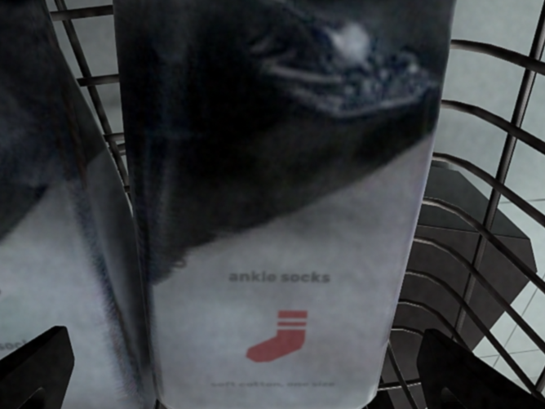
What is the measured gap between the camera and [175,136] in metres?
0.113

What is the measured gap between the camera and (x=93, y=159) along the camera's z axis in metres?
0.135

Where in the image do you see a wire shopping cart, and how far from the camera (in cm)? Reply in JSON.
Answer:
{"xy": [533, 61], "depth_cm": 11.6}

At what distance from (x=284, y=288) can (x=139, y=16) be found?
0.306ft

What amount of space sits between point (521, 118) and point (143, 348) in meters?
0.170

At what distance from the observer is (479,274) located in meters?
0.168

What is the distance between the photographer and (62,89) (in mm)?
118

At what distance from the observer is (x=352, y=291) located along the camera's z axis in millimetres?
139

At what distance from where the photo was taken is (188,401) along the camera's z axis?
0.160m

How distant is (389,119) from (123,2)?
0.257ft

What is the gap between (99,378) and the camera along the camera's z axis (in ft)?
0.517

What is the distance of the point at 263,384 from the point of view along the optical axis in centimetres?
15.8

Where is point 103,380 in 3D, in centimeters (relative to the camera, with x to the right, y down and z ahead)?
(-6.6, 6.8, 15.8)

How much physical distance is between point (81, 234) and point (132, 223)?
0.127 ft

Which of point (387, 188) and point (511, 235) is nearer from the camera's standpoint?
point (387, 188)

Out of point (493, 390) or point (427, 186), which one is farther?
point (427, 186)

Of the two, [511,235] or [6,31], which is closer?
[6,31]

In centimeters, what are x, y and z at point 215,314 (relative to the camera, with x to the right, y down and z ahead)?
(-2.0, 3.9, 14.2)
